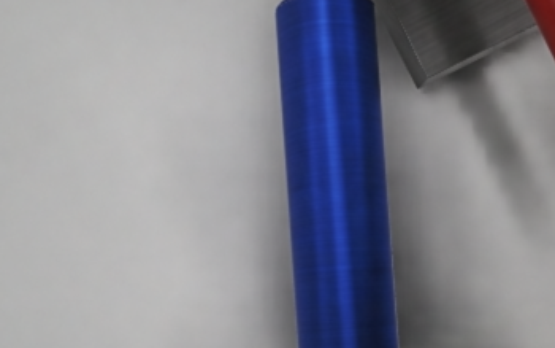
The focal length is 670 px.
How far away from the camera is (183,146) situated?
0.20 m

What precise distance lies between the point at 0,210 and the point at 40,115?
0.03 m

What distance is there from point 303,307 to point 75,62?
98 mm

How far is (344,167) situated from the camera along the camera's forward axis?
0.564ft

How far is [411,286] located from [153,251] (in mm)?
77

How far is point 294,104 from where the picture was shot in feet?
0.59

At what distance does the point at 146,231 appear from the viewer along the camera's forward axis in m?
0.20

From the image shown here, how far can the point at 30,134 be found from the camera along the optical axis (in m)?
0.20

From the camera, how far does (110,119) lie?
202 mm

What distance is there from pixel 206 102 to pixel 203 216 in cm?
3.4

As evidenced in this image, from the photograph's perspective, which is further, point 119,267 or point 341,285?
point 119,267

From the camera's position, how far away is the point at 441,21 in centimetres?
19.0

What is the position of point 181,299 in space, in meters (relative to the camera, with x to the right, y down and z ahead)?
(-0.028, 0.037, 0.196)

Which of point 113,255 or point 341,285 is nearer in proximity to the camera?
point 341,285

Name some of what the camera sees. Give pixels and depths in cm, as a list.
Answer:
- blue cylinder (349, 142): 17.3 cm

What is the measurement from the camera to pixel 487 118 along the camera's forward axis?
202 mm

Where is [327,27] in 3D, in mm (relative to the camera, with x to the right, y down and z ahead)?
(13, -38, 176)
